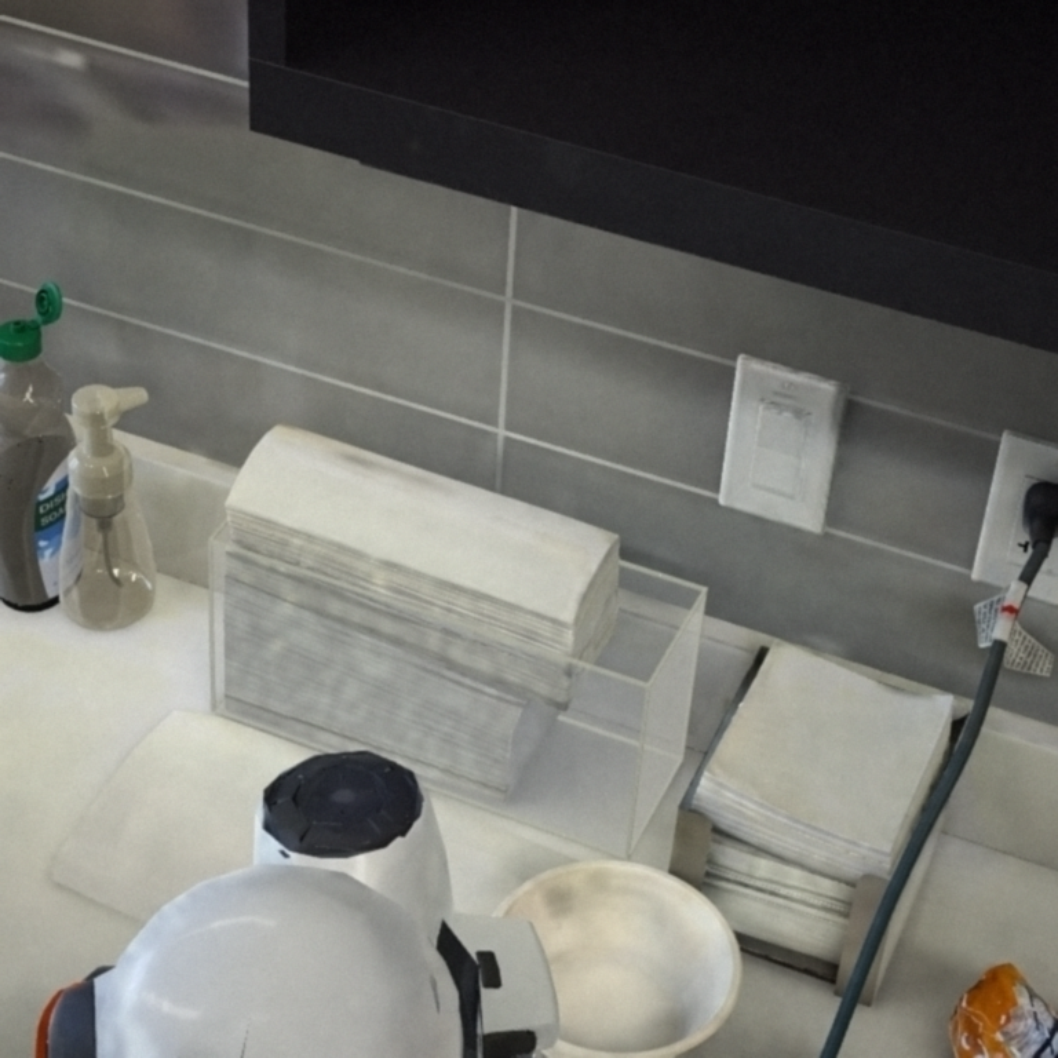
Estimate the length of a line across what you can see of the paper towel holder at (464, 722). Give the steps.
True size ≈ 32.6 cm
Opposite edges: (208, 577), (687, 730)
Apparent size = √((687 − 208)² + (730 − 577)²) = 503 px
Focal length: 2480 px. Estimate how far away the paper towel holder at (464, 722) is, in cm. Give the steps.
Distance from the camera = focal length × true size / apparent size = 2480 × 32.6 / 503 = 160.7 cm
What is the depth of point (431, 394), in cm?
161.5
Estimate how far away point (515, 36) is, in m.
1.123
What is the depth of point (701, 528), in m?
1.590
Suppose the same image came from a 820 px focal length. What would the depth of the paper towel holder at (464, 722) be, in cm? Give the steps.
Distance from the camera = focal length × true size / apparent size = 820 × 32.6 / 503 = 53.1 cm
